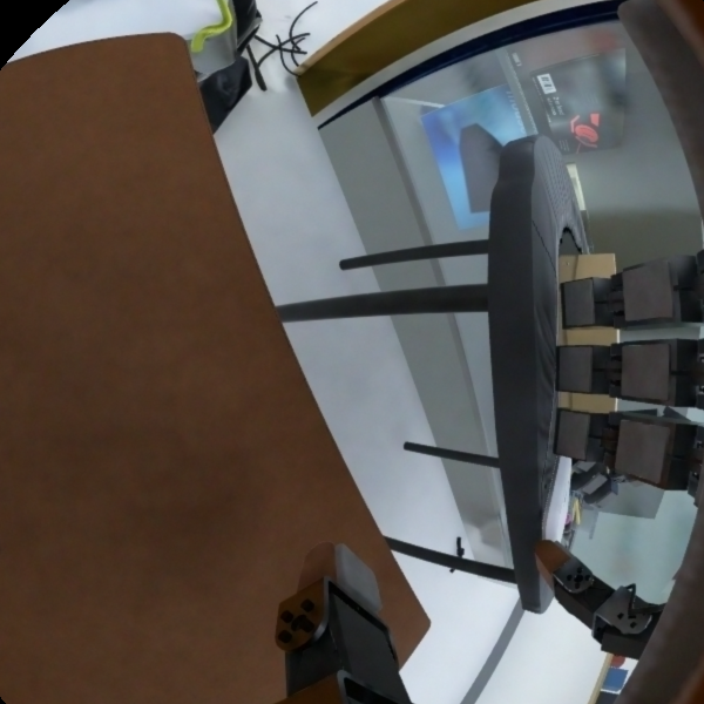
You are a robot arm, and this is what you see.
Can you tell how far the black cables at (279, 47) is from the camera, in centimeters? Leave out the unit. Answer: 48.5
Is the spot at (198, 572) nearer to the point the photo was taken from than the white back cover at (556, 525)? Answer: Yes
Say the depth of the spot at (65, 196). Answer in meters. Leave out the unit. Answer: 0.101
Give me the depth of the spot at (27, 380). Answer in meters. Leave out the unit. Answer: 0.094
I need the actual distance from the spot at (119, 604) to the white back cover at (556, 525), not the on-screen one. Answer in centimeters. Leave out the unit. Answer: 26.1
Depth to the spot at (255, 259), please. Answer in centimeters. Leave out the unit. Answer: 17.3
